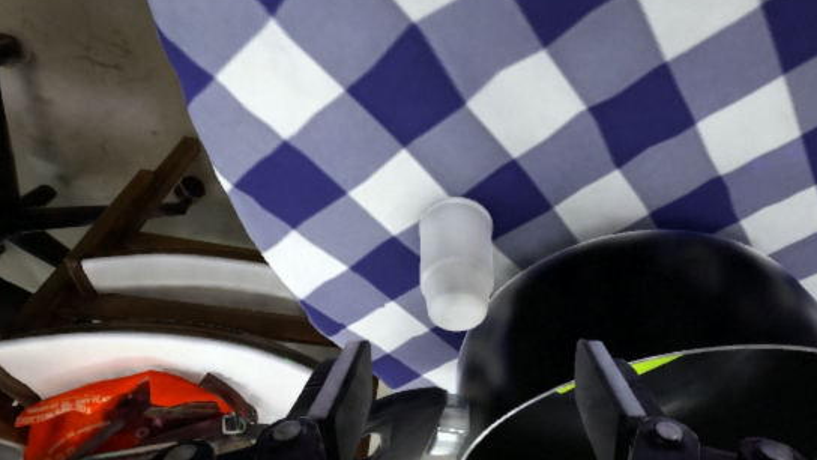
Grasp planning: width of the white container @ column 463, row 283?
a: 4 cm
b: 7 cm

a

